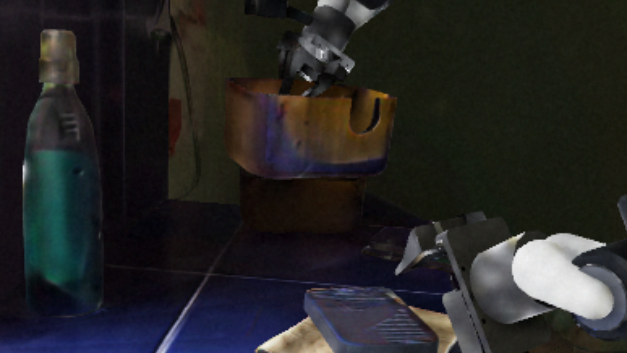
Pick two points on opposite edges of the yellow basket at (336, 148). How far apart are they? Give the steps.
Actual size ≈ 19.9 cm
Edge pixels: (223, 126), (392, 132)
Apparent size = √((392 − 223)² + (132 − 126)²) = 169 px
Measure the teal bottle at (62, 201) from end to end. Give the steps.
Actual size ≈ 22.6 cm
Edge pixels: (58, 84), (66, 317)
Apparent size = √((66 − 58)² + (317 − 84)²) = 233 px
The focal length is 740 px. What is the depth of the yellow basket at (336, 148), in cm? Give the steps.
Distance = focal length × actual size ÷ apparent size = 740 × 19.9 ÷ 169 = 87.1 cm
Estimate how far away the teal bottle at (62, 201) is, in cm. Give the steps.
Distance = focal length × actual size ÷ apparent size = 740 × 22.6 ÷ 233 = 71.8 cm
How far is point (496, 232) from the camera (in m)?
0.564
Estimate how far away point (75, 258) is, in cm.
71.8
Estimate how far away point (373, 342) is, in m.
0.658
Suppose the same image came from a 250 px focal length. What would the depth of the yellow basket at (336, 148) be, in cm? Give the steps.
Distance = focal length × actual size ÷ apparent size = 250 × 19.9 ÷ 169 = 29.4 cm
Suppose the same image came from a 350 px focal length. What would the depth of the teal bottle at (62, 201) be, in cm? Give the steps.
Distance = focal length × actual size ÷ apparent size = 350 × 22.6 ÷ 233 = 33.9 cm
